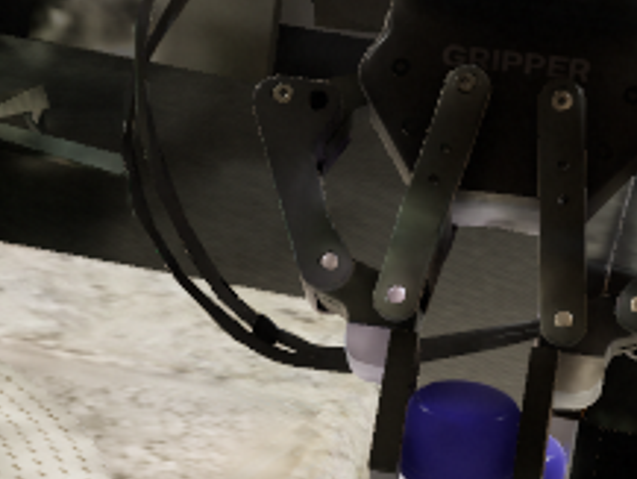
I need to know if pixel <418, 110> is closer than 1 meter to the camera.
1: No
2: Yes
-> 2
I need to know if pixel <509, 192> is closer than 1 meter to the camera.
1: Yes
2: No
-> 1
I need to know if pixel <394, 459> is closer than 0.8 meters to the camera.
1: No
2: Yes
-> 2
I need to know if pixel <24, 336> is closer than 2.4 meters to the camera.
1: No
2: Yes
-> 2
